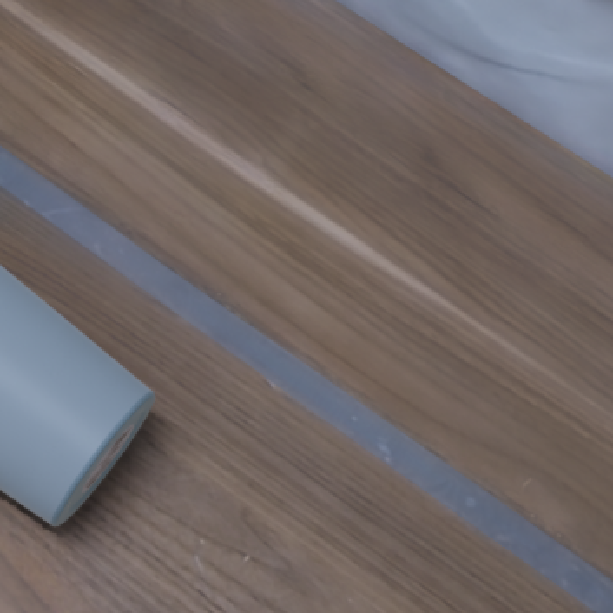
Next, the distance between the grey tapered cylinder at column 21, row 395 and the spot at pixel column 221, row 249. [inches]
7.2
In terms of depth, which comes first from the camera: the spot at pixel column 143, row 561 or the spot at pixel column 221, row 249?
spot at pixel column 143, row 561
What is the Euclidean distance between the spot at pixel column 143, row 561 and the spot at pixel column 396, row 228? [inches]
10.0
The spot at pixel column 23, row 382 vs the spot at pixel column 87, row 99, which is nearer the lens?
spot at pixel column 23, row 382
I'd like the distance from the camera to the grey tapered cylinder at column 21, row 395. [inches]
17.9
Tell which is farther away: the spot at pixel column 124, row 565 or the spot at pixel column 396, row 228.
spot at pixel column 396, row 228
